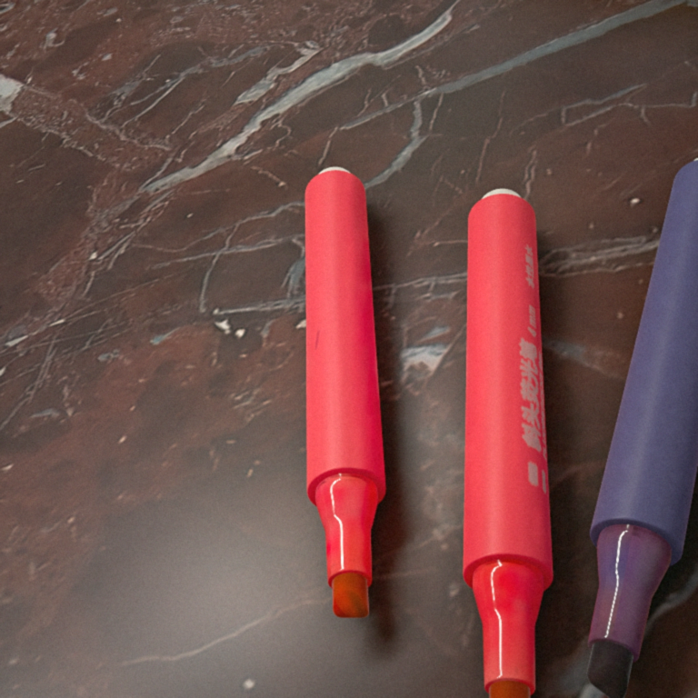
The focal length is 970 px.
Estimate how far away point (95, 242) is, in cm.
27.3
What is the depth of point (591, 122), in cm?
25.5
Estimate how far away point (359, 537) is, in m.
0.17
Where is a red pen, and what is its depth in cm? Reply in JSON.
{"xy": [500, 256], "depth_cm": 20.5}
